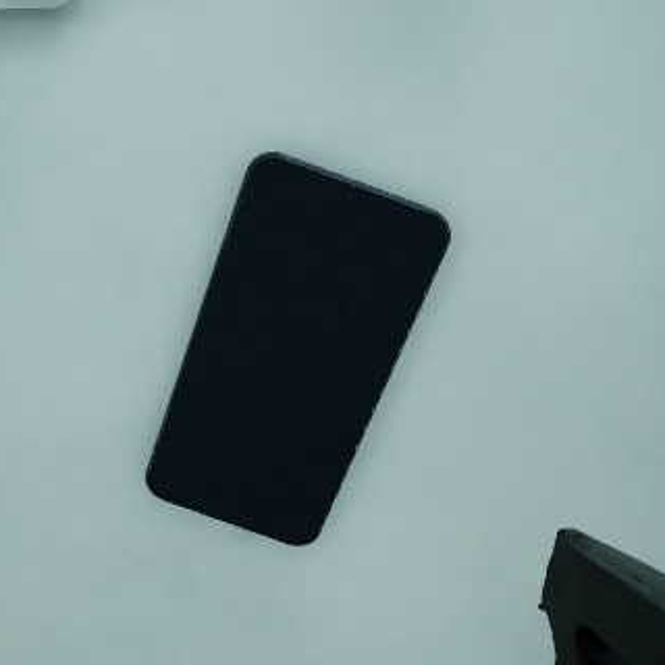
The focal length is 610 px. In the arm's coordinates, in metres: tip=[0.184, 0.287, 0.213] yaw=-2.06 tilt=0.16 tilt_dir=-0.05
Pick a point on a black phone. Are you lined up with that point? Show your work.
Black phone: pixel (275, 389)
Spot straight below the gripper: (285, 324)
Gap right in the image ≈ -0.004 m
Gap up in the image ≈ -0.027 m
Image right, in the arm's axes = (cos(yaw), sin(yaw)) = (cos(-2.06), sin(-2.06)) = (-0.470, -0.883)
Image up, in the arm's axes = (-sin(yaw), cos(yaw)) = (0.883, -0.470)
Move = gap right × image right + gap up × image up = -0.004 × (-0.470, -0.883) + (-0.027) × (0.883, -0.470) = (-0.022, 0.016) m
Goal = tip + move = (0.184, 0.287) + (-0.022, 0.016) = (0.162, 0.303) m
Length of the move = √((-0.022)² + 0.016²) = 0.027 m
Lined up (within 0.02 m)? 0.027 ≥ 0.02, so no
